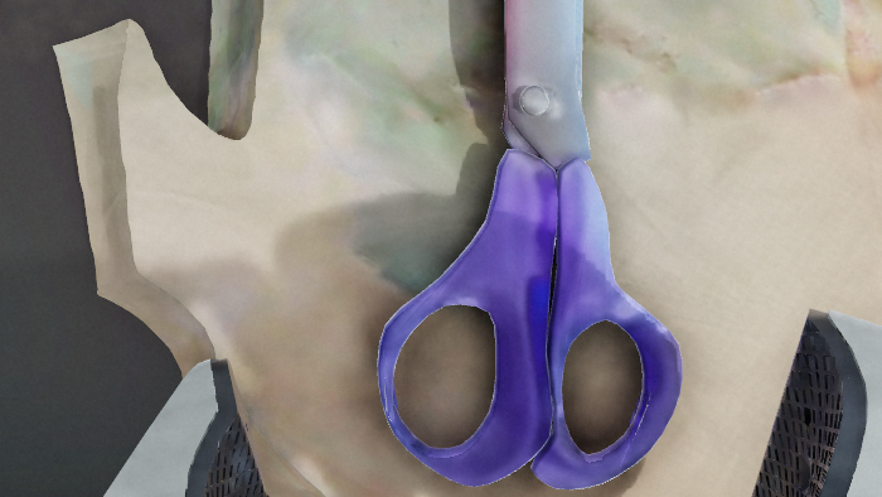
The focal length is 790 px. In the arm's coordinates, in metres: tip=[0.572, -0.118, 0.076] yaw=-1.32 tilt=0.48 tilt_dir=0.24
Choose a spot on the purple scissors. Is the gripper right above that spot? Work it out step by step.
Purple scissors: at (565, 208)
Going straight down, the gripper lands at: (511, 345)
Gap right in the picture ≈ 0.009 m
Gap up in the picture ≈ 0.024 m
Picture right, in the arm's axes = (cos(yaw), sin(yaw)) = (cos(-1.32), sin(-1.32)) = (0.248, -0.969)
Picture up, in the arm's axes = (-sin(yaw), cos(yaw)) = (0.969, 0.248)
Move = gap right × picture right + gap up × picture up = 0.009 × (0.248, -0.969) + 0.024 × (0.969, 0.248) = (0.025, -0.003) m
Target = tip + move = (0.572, -0.118) + (0.025, -0.003) = (0.597, -0.121) m
Length of the move = √(0.025² + (-0.003)²) = 0.025 m
Lined up (within 0.02 m)? 0.025 ≥ 0.02, so no
